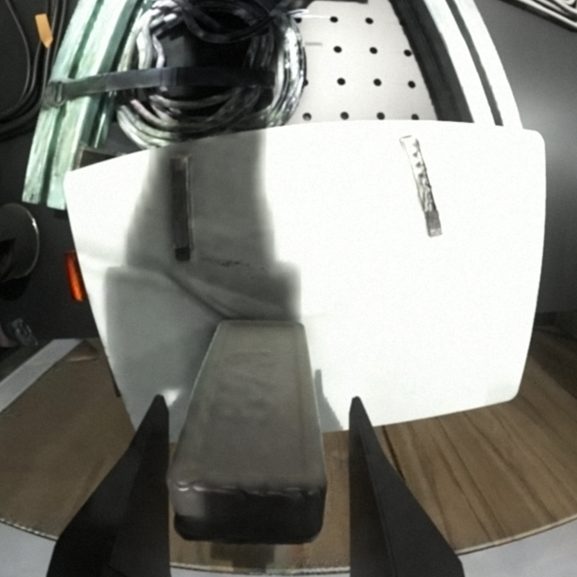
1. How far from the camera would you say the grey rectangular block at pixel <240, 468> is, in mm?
98
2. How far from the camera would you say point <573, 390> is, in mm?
738
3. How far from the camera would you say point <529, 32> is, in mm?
204
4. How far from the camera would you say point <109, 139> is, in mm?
218
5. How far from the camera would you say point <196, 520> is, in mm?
92
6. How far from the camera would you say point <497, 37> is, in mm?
208
